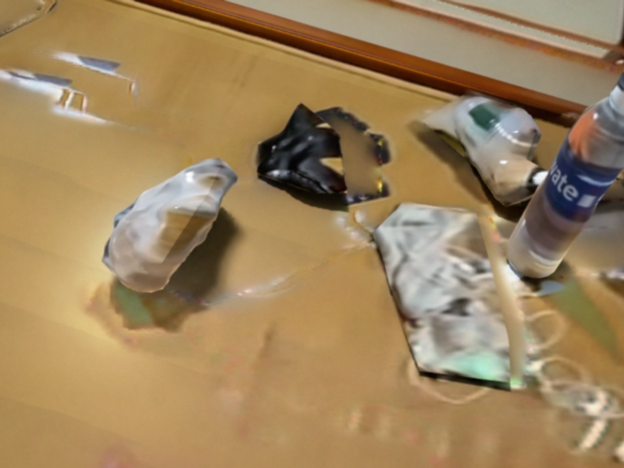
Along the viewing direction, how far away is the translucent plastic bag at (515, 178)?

122.2cm

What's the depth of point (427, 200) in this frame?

126.2cm

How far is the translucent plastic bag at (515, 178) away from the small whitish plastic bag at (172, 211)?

47.2cm

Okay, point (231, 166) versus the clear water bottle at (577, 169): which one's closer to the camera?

The clear water bottle at (577, 169)

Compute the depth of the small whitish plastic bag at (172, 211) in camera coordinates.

105.3cm

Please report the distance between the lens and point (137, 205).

108.9cm

